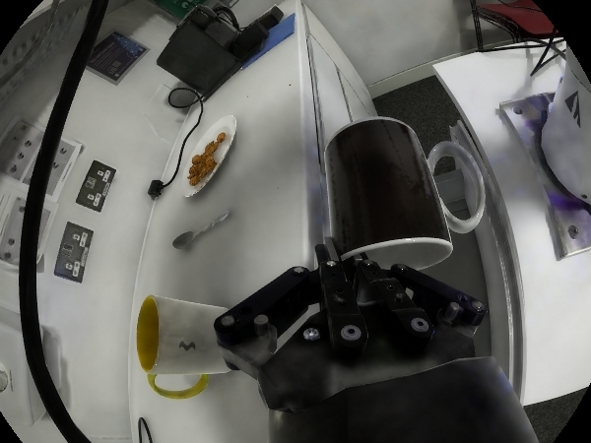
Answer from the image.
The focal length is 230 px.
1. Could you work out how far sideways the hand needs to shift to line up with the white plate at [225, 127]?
Left 17.0 centimetres
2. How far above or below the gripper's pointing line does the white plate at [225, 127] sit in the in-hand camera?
Up 11.2 centimetres
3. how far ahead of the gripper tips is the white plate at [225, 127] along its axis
33.1 centimetres
